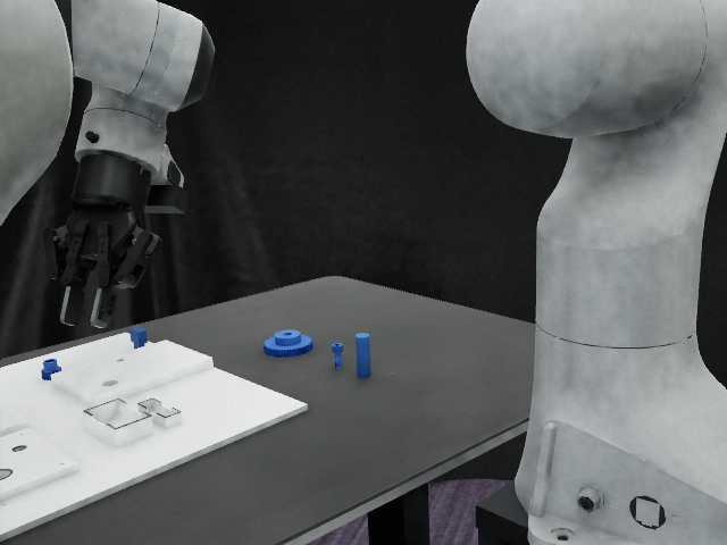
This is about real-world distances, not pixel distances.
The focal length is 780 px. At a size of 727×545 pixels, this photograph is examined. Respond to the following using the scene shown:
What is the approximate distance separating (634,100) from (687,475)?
0.770ft

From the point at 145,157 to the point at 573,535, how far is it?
0.554 meters

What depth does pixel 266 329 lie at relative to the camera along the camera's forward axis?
1072mm

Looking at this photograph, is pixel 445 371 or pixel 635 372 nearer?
pixel 635 372

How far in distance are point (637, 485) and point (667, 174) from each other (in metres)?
0.205

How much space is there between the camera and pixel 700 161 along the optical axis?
1.673 feet

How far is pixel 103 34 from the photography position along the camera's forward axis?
0.715 metres

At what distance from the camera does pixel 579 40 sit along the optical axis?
16.19 inches

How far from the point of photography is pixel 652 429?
503 mm

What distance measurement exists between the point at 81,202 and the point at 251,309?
403 mm

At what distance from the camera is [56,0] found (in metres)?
0.690

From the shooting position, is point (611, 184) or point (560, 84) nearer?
point (560, 84)

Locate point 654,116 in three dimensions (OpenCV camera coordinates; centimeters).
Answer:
(18.5, -9.9, 49.3)

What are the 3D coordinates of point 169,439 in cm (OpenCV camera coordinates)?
(-18.4, 16.0, 73.9)

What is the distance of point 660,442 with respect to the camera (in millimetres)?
499

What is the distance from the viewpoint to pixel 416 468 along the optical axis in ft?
2.216

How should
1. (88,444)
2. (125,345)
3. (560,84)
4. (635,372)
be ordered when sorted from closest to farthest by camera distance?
(560,84)
(635,372)
(88,444)
(125,345)
